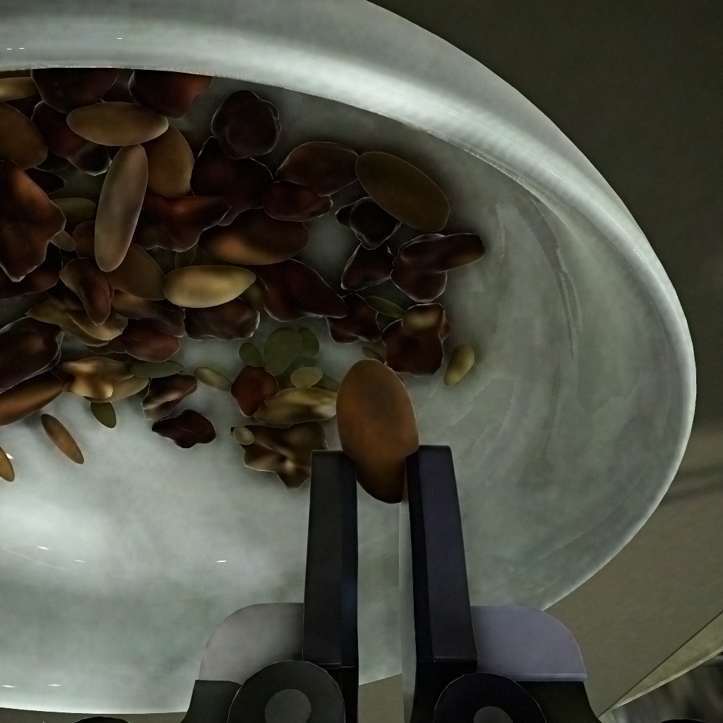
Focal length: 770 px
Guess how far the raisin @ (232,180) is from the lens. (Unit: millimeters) About 135 mm from the camera.
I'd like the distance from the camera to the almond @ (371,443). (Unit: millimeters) It's roughly 109 mm from the lens.
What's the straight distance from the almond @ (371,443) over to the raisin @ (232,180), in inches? ~2.2 in
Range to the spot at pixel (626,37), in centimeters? 14.4 cm.
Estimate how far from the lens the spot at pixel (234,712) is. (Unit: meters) Approximately 0.080 m.
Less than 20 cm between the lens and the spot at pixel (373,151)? yep
